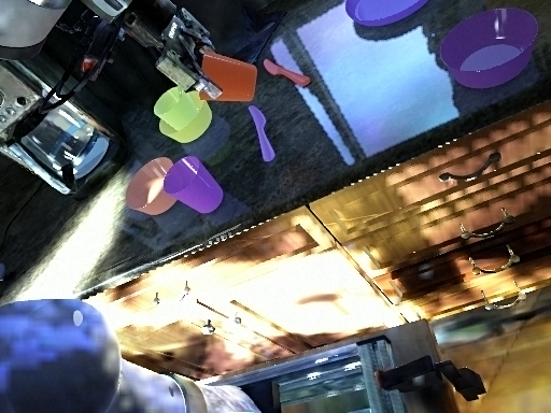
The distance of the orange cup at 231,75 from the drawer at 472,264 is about 0.66 meters.
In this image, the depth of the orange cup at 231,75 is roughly 0.64 meters.
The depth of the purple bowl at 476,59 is 0.61 meters.
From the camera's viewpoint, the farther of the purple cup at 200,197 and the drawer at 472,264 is the drawer.
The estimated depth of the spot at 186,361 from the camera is 1.25 meters.
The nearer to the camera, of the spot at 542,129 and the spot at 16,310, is the spot at 16,310.
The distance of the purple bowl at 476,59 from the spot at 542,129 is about 0.15 meters.
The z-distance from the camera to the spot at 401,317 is 1.18 meters.
